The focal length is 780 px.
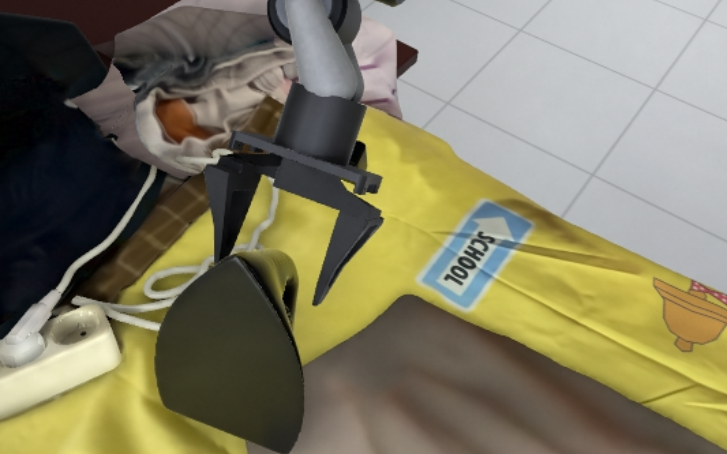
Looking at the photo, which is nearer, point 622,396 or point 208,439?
point 208,439

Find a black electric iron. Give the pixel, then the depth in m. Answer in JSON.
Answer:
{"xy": [235, 361], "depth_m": 0.533}

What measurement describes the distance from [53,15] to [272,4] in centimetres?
77.1

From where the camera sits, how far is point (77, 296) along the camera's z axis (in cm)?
67.0

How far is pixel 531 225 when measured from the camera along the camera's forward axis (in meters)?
0.781

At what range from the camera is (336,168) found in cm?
52.0

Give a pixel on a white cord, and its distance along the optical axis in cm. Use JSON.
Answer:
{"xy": [116, 310], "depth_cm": 66.8}

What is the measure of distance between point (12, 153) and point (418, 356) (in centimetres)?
41.4

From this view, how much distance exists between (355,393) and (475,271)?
0.569ft

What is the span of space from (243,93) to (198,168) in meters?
0.136

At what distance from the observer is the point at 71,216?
2.337ft

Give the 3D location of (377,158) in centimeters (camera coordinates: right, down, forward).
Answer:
(1.4, -7.2, 82.1)

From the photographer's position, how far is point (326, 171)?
0.522 m

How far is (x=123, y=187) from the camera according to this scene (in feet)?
2.469

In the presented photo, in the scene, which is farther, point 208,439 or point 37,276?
point 37,276

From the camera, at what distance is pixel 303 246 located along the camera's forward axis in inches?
29.26

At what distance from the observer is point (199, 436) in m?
0.610

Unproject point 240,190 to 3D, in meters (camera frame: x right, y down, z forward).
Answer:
(-0.090, -0.027, 0.567)

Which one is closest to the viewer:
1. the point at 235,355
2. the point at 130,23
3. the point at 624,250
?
the point at 235,355
